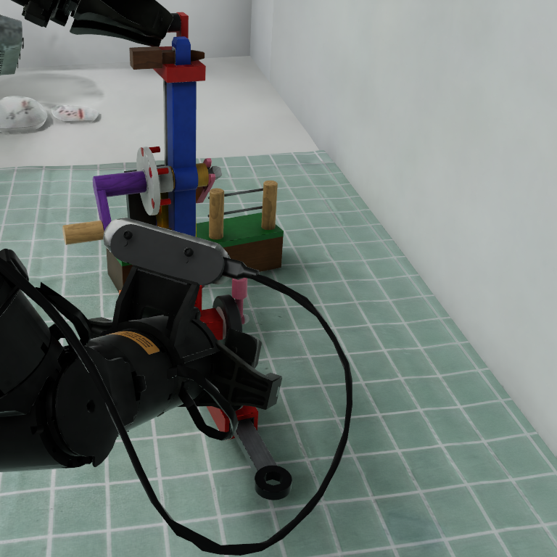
Q: Need depth of the white wrapper @ column 12, row 106 from the camera.
(1) 131.9 centimetres (2) 64.5 centimetres
A: 1
Q: Checking: how far is the dark brown peg @ column 149, row 59 from my camera right now?
(1) 37.3 centimetres (2) 58.0 centimetres
A: 2
Q: how far away is the grey bar @ column 247, row 433 from the camera in this shot
(1) 57.9 centimetres (2) 38.6 centimetres
A: 1
Q: Need depth of pixel column 266, row 314 from the camera.
(1) 78.9 centimetres (2) 54.8 centimetres
A: 1
Q: Tell me how far into the scene pixel column 521, row 299 sits, measured from the camera.
(1) 16.0 centimetres (2) 7.8 centimetres (3) 32.5 centimetres (4) 66.2 centimetres
A: 4
Q: Depth check: is the crank @ column 91, row 233 in front of pixel column 115, row 128 from the camera's point of view?
(1) No (2) Yes
A: 2
